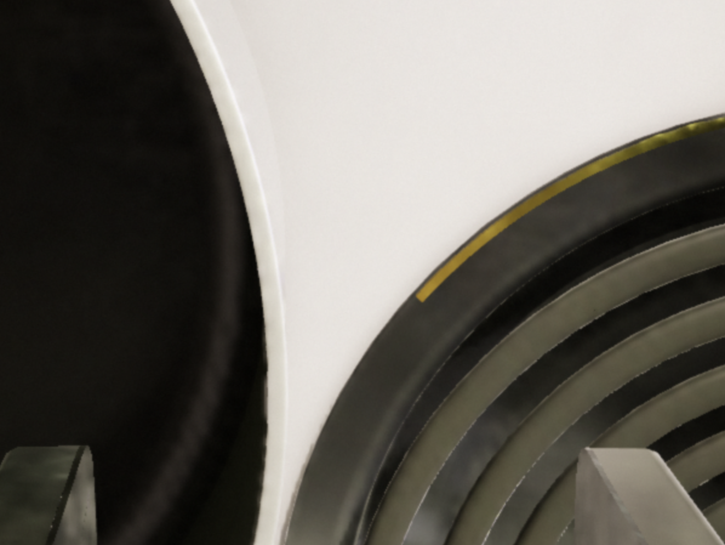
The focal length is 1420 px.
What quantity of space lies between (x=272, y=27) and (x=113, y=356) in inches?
2.92

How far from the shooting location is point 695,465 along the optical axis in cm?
29.8

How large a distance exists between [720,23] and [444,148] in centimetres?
6.2

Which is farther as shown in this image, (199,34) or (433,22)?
(433,22)

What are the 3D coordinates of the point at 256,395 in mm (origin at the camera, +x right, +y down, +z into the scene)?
(-19, 22, 255)

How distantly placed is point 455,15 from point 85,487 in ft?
0.62

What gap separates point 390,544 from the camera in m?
0.30

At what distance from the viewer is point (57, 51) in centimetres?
26.9

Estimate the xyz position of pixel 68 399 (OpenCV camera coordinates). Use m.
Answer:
(-0.059, 0.026, 0.285)

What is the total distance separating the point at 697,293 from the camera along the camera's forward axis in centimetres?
34.0

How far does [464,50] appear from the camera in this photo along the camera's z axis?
0.29 metres

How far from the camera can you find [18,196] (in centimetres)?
27.5

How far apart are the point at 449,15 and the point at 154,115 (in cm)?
6.4

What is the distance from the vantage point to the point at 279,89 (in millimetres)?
291

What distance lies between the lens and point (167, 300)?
0.28m

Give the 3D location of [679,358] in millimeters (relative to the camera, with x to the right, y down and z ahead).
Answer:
(76, 21, 347)

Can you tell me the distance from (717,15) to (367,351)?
10.0 cm

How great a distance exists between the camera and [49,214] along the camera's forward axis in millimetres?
276

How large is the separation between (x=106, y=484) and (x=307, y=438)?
45mm
